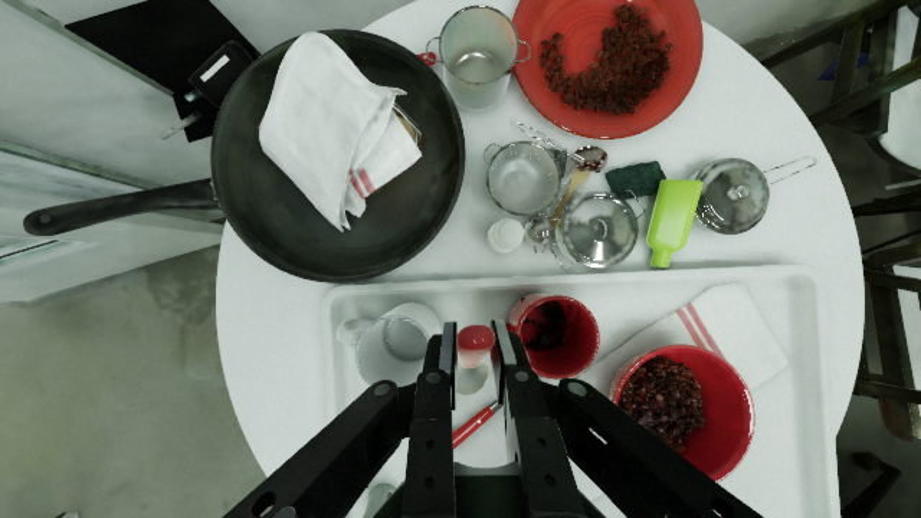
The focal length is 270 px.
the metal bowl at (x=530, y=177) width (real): 4 inches
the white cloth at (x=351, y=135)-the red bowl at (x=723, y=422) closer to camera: The white cloth
